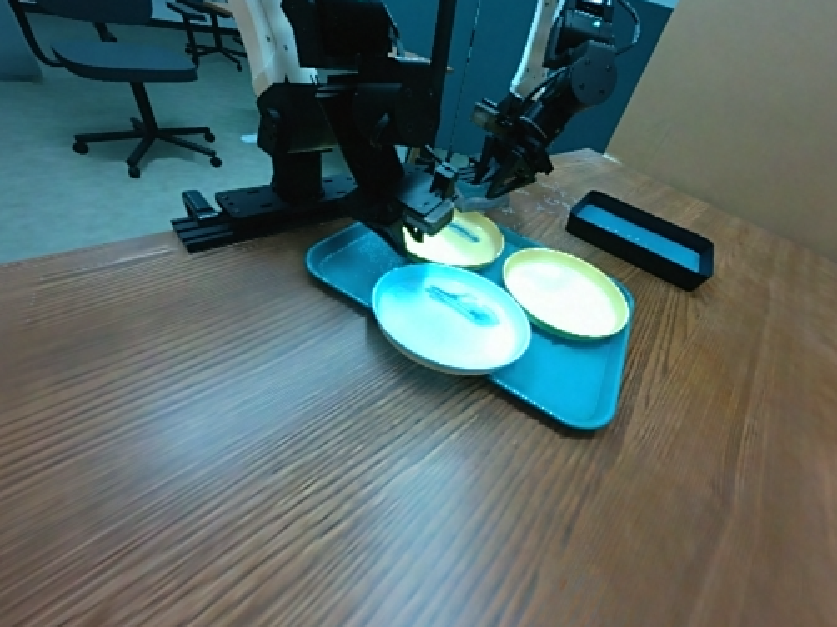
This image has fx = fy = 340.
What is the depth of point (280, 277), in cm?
41.8
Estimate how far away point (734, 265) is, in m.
0.738
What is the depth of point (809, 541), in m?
0.315
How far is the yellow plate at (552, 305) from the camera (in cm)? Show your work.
Real size ≈ 18.5 cm
Edge pixels: (503, 265), (623, 325)
Size in the image = √((623 − 503)² + (325 − 265)²) = 134 px
Distance = focal length × real size / size in the image = 340 × 18.5 / 134 = 46.9 cm
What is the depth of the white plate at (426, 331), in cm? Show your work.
Real size ≈ 18.1 cm
Edge pixels: (377, 283), (519, 355)
Size in the image = √((519 − 377)² + (355 − 283)²) = 159 px
Distance = focal length × real size / size in the image = 340 × 18.1 / 159 = 38.7 cm
